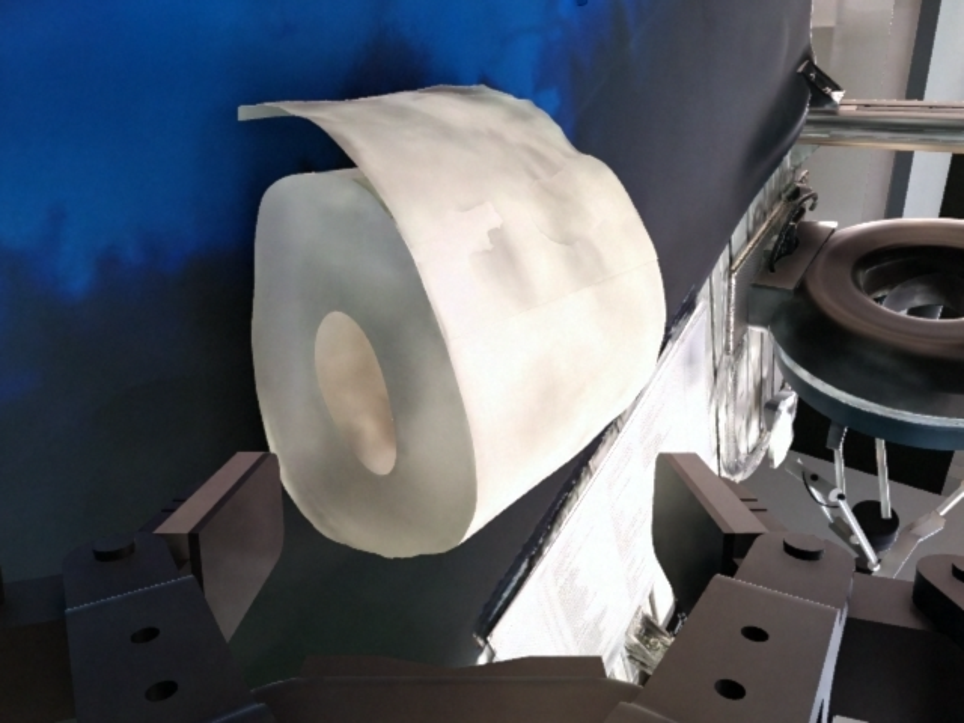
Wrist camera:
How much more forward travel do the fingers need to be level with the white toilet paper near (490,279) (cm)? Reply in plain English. For the fingertips to be even with the white toilet paper near (490,279), the arm must advance 4.4cm.
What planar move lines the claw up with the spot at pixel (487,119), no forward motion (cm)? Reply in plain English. The gripper is lined up with the spot at pixel (487,119) once it moves 0.5cm to the right and 8.5cm up.
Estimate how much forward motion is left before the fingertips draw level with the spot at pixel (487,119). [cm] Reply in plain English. To be level with the spot at pixel (487,119), the gripper must still advance 9.3cm.
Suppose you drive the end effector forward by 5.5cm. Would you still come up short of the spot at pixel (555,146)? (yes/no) yes
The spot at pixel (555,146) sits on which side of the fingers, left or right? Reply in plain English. Compared with the jaws, the spot at pixel (555,146) is off to the right.
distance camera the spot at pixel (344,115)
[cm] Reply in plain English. The distance between the lens and the spot at pixel (344,115) is 17.3cm.
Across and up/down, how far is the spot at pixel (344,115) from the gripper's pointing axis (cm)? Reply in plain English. The alignment correction needed for the spot at pixel (344,115) in the end effector's frame is 3.3cm to the left and 8.1cm up.
